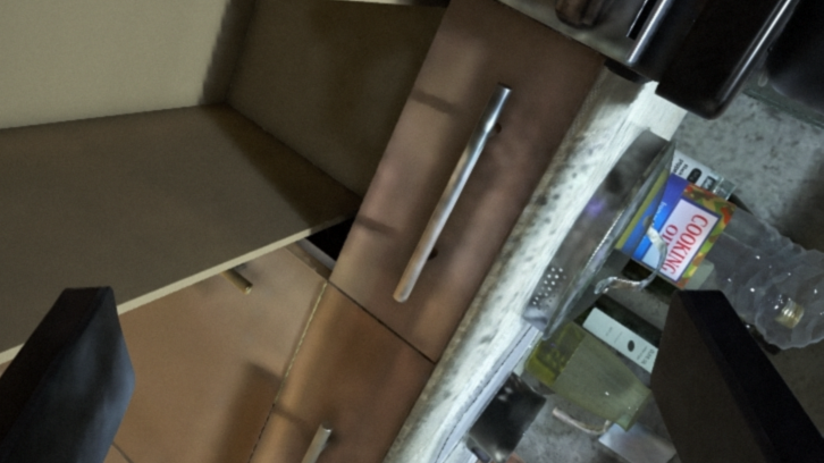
Input: left or right for point x=682, y=75
A. left
B. right
Output: B
Input: Does point x=68, y=227 lie closer than 700 millimeters to the tips of the claw?
A. No
B. Yes
Output: B
Input: Approach-axis distance from fingertips to point x=682, y=75, please.
A. 1821 millimeters
B. 441 millimeters
C. 217 millimeters
D. 896 millimeters
Output: C
